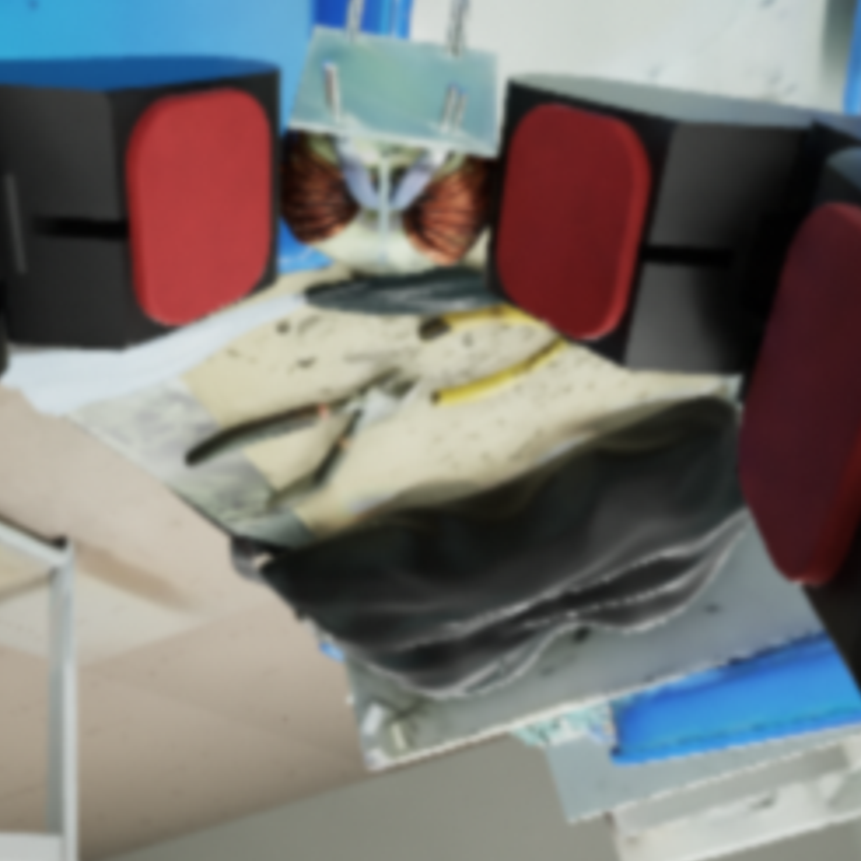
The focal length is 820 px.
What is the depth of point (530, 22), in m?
0.250
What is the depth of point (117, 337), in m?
0.122
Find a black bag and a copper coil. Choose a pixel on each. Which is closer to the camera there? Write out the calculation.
Black bag: pixel (456, 589), depth: about 43.2 cm
Copper coil: pixel (376, 159), depth: about 14.7 cm
Comparison: 14.7 < 43.2
Closer to the camera: copper coil
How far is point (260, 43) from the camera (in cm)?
23.2
